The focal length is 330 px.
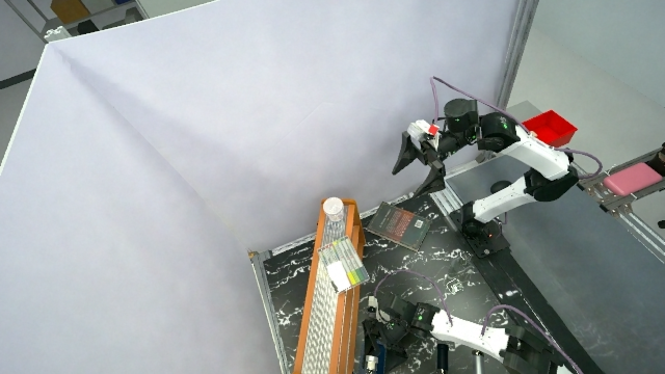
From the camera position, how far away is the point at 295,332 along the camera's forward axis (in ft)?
3.638

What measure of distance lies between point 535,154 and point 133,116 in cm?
93.5

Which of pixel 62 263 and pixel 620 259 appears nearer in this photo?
pixel 62 263

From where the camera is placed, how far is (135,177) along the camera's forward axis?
2.194 ft

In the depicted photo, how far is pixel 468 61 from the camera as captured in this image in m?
0.953

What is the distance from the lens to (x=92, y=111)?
624mm

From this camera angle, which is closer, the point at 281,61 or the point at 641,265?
the point at 281,61

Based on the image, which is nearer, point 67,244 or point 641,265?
point 67,244

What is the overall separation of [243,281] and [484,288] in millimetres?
792

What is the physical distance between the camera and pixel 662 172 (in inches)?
46.42

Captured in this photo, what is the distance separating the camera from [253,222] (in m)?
1.184

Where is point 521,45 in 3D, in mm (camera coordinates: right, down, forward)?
(555, -418, 968)

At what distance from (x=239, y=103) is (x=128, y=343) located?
515 mm

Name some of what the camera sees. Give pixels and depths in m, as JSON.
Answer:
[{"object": "pink rounded block", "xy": [637, 181], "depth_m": 1.168}, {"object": "dark green book", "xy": [387, 216], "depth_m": 1.281}]

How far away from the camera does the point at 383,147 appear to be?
3.493 feet

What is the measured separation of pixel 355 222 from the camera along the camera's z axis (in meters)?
1.111

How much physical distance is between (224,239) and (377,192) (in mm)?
585

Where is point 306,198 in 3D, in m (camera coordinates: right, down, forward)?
(-0.092, 0.041, 1.141)
